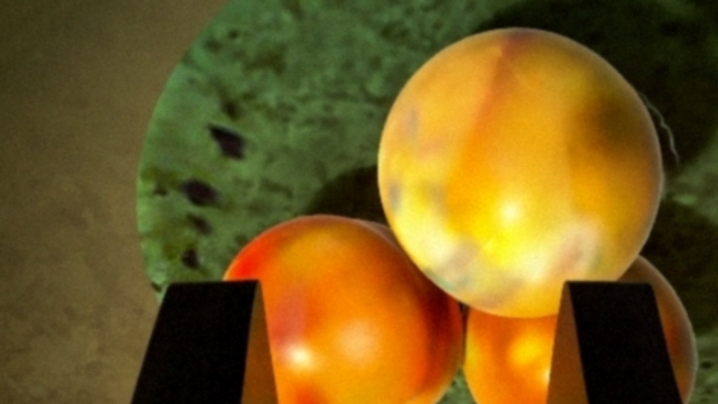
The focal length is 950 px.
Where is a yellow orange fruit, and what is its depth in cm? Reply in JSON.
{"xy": [509, 178], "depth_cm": 18.7}
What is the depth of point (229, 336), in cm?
7.4
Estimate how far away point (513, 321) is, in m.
0.235
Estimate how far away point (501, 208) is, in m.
0.189
